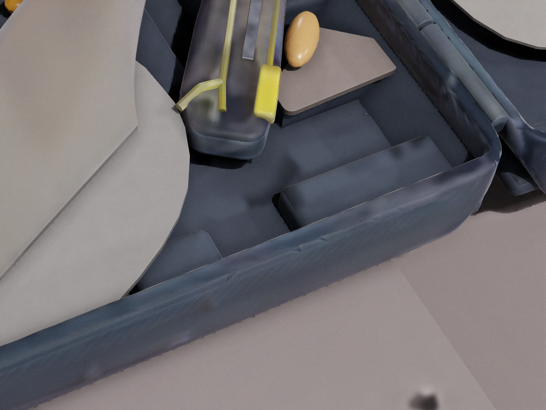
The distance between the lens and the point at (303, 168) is 59cm.
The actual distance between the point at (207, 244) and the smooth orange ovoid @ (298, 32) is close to 11cm.
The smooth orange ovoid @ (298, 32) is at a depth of 60cm.
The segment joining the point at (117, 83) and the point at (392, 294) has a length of 14cm.
